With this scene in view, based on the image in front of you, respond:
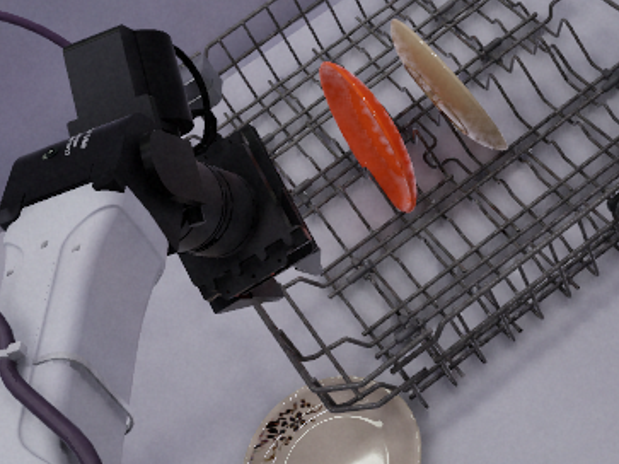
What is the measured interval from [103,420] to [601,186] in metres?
0.579

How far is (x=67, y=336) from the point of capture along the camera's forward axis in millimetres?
438

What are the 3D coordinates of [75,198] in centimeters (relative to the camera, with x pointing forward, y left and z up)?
(50.3, 10.7, 1.5)

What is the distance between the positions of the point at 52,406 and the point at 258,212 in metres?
0.303

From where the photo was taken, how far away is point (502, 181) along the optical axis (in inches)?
36.91

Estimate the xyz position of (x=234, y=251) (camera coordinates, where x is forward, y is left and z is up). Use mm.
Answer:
(692, 48, -12)

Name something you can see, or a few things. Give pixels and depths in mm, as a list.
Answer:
- beige plate [422, 57]: 887 mm
- red orange plate [369, 123]: 968 mm

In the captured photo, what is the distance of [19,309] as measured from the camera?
1.502ft

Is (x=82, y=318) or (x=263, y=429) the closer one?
(x=82, y=318)

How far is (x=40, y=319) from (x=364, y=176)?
1.979ft

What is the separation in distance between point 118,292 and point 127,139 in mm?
83

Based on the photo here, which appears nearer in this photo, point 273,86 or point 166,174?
point 166,174

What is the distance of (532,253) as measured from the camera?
0.783 meters

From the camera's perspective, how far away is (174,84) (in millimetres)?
622

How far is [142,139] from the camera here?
536 millimetres

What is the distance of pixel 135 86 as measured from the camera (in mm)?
593

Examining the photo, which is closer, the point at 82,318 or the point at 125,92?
the point at 82,318

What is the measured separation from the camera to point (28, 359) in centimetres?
43.2
